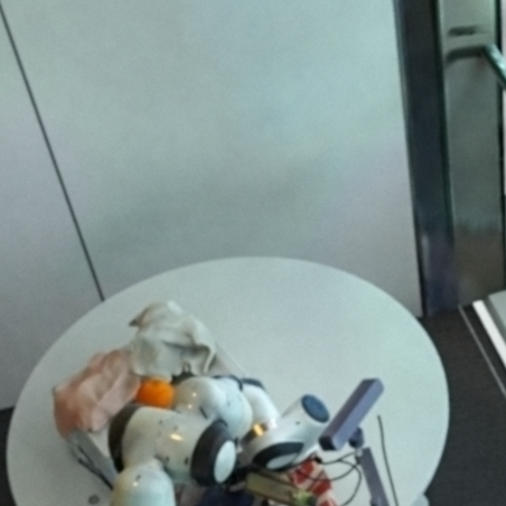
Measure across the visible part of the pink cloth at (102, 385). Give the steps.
True size ≈ 22.0 cm
Endpoints: (55, 426), (129, 363)
Apparent size = √((129 − 55)² + (426 − 363)²) = 97 px
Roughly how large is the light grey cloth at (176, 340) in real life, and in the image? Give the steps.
True size ≈ 18.0 cm
Endpoints: (130, 344), (213, 338)
Apparent size = √((213 − 130)² + (344 − 338)²) = 83 px
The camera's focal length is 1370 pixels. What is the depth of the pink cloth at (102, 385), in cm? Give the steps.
Depth = focal length × true size / apparent size = 1370 × 22.0 / 97 = 310.7 cm
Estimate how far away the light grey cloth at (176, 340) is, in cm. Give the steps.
Depth = focal length × true size / apparent size = 1370 × 18.0 / 83 = 297.1 cm
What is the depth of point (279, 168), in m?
3.702
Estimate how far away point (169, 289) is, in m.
3.384
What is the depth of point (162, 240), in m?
3.811
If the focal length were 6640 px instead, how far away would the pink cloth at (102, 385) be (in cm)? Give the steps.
Depth = focal length × true size / apparent size = 6640 × 22.0 / 97 = 1506.0 cm
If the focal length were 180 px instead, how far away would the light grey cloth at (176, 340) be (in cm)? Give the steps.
Depth = focal length × true size / apparent size = 180 × 18.0 / 83 = 39.0 cm
